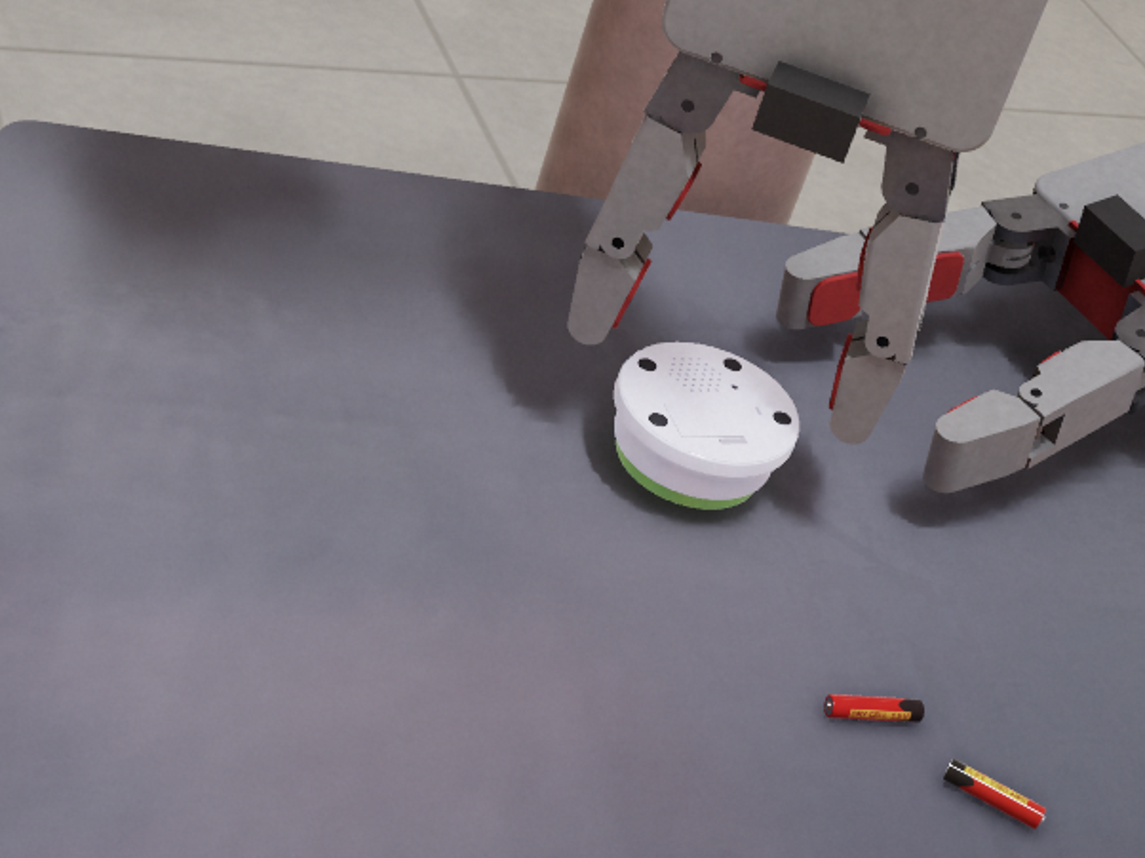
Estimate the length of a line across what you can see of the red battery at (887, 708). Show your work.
Physical span ≈ 4.5 cm
Edge pixels: (823, 705), (924, 711)
Apparent span = sqrt((924 - 823)^2 + (711 - 705)^2) = 101 px
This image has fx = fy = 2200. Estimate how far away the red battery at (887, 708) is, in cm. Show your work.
Distance from the camera = focal length * physical span / apparent span = 2200 * 4.5 / 101 = 98.0 cm
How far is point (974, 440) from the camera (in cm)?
102.5
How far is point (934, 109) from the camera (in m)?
0.897
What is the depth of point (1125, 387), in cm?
107.7
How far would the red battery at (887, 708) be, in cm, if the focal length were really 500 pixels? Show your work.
Distance from the camera = focal length * physical span / apparent span = 500 * 4.5 / 101 = 22.3 cm
